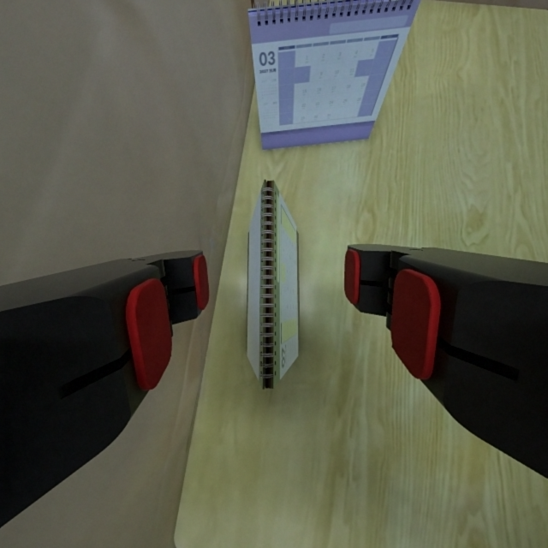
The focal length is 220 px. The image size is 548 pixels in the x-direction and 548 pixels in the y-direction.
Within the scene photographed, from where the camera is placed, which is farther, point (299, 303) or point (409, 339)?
point (299, 303)

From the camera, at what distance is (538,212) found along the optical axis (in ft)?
1.221

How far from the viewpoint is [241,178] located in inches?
15.43

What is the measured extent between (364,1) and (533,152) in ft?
1.290

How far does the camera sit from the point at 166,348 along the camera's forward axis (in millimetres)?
85

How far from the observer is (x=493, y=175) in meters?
0.383

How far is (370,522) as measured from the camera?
1.025 feet

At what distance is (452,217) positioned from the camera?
1.226 ft

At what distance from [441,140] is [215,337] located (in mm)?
520

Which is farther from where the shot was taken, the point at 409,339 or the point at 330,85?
the point at 330,85

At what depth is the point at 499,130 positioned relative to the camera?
39.5 centimetres

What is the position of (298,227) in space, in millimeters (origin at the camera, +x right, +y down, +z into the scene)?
(42, -79, 377)

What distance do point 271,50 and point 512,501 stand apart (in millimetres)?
687

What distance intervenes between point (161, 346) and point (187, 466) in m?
0.369

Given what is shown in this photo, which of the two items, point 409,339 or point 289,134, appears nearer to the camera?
point 409,339

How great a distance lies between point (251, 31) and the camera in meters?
0.255

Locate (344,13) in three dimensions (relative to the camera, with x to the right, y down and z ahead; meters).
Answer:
(0.079, -0.293, 0.248)
